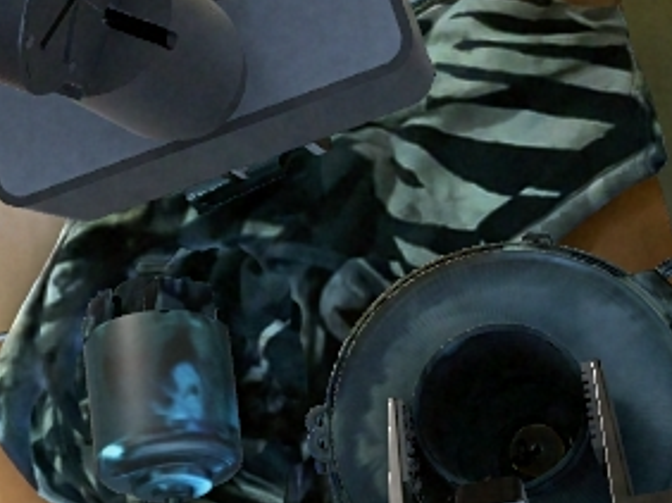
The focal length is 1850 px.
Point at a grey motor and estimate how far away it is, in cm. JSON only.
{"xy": [141, 344], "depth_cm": 81.8}
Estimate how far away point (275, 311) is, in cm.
87.6
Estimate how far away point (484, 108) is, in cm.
87.1
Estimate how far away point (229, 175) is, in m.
0.73
